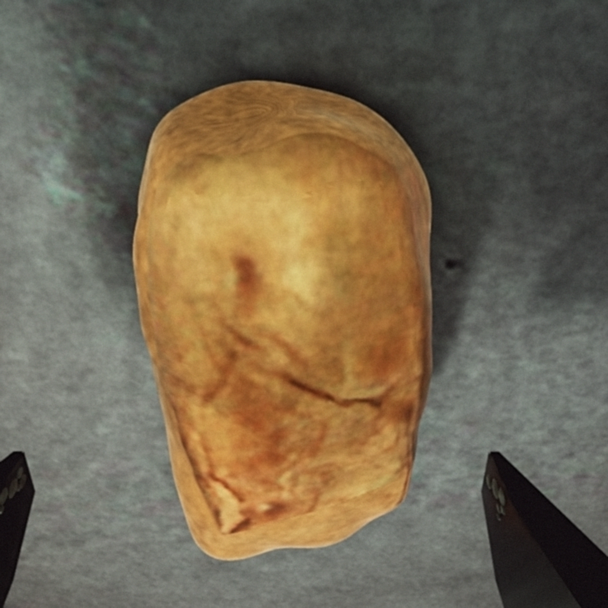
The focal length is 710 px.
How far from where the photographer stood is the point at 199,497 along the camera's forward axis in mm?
123

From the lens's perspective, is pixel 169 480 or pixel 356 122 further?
pixel 169 480

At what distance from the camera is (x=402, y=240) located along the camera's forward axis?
4.02 inches

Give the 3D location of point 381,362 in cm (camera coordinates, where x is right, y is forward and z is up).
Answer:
(1.2, 10.6, -0.9)

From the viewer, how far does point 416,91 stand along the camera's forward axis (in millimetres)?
130

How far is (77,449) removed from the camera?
181 mm

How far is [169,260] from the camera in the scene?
99mm

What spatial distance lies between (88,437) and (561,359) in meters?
0.116

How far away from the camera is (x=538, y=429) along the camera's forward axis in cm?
17.4

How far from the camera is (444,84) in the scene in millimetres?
130

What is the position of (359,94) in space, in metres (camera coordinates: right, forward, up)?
(0.010, 0.131, 0.039)

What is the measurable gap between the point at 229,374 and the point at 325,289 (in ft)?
0.063

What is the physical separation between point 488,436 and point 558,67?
0.293 feet

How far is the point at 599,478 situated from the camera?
182mm

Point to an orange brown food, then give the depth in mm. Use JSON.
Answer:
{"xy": [274, 318], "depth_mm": 100}

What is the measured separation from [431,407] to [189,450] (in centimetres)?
7.4

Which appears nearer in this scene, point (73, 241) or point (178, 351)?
point (178, 351)
